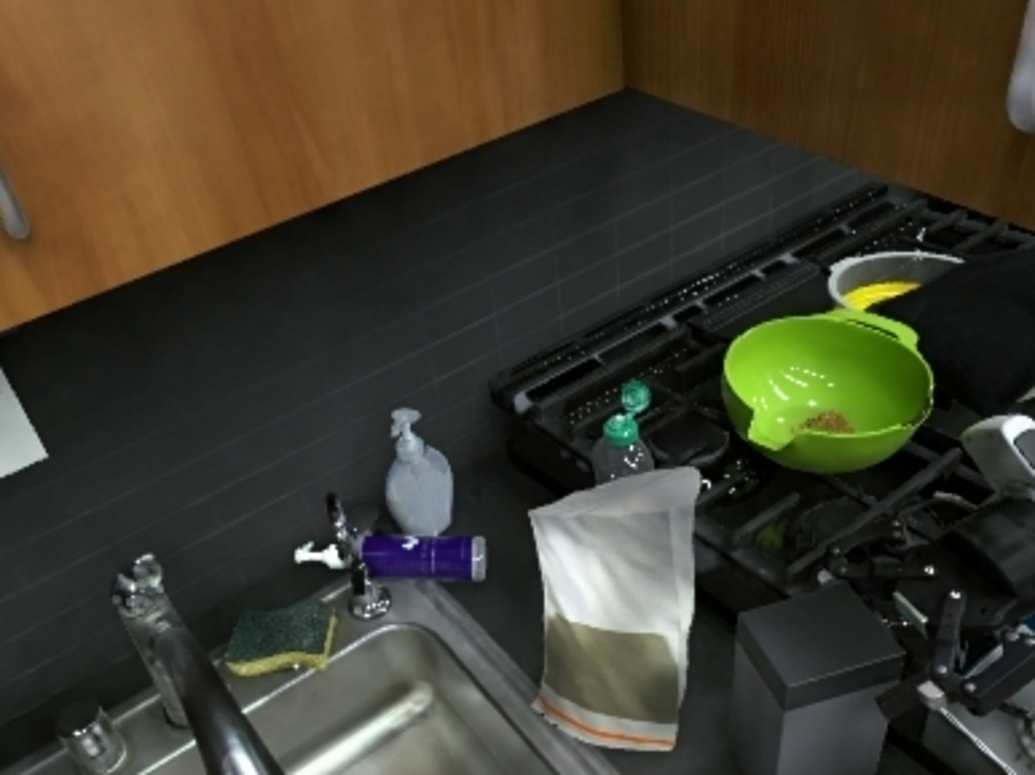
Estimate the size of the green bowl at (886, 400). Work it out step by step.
Actual size ≈ 19.1 cm
Opposite edges: (727, 409), (932, 376)
Apparent size = √((932 − 727)² + (409 − 376)²) = 208 px
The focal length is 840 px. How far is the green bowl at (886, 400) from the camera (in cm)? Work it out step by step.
Distance from the camera = focal length × actual size ÷ apparent size = 840 × 19.1 ÷ 208 = 77.1 cm
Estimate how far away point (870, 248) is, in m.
1.204
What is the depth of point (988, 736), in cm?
61.8
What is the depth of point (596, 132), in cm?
97.0
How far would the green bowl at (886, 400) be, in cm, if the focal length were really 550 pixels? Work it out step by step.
Distance from the camera = focal length × actual size ÷ apparent size = 550 × 19.1 ÷ 208 = 50.5 cm
